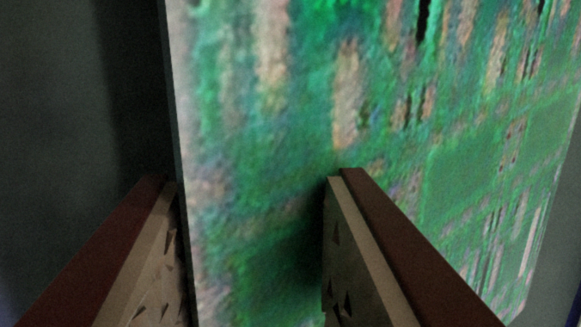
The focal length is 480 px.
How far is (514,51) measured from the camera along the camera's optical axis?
10.0cm

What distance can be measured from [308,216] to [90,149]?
3.7 cm

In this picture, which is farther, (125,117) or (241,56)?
(125,117)

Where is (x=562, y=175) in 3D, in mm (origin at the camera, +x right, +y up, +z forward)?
(144, -6, 262)

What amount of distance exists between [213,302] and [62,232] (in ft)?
0.107

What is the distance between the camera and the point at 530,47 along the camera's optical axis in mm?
105

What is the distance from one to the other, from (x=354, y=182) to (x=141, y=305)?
0.032 meters

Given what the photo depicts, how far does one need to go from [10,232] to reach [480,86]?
8.7cm

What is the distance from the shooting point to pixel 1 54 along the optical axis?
63 millimetres

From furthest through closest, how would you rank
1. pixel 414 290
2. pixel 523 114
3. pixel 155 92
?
1. pixel 523 114
2. pixel 155 92
3. pixel 414 290

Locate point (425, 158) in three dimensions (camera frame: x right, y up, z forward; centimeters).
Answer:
(2.4, 0.1, 8.8)

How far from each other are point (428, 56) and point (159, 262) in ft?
0.177

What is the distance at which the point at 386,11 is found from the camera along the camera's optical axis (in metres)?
0.067

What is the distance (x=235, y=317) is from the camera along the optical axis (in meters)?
0.064

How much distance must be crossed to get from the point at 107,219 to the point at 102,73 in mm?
31

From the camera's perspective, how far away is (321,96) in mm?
63

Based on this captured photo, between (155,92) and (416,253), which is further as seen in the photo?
(155,92)

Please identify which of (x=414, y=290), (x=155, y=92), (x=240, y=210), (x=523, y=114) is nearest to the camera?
(x=414, y=290)

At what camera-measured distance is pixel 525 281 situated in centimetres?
16.3

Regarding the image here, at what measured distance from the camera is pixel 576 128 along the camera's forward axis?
25.2cm

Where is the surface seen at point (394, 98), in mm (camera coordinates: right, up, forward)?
(16, 10, 75)

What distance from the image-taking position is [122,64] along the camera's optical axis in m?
0.075
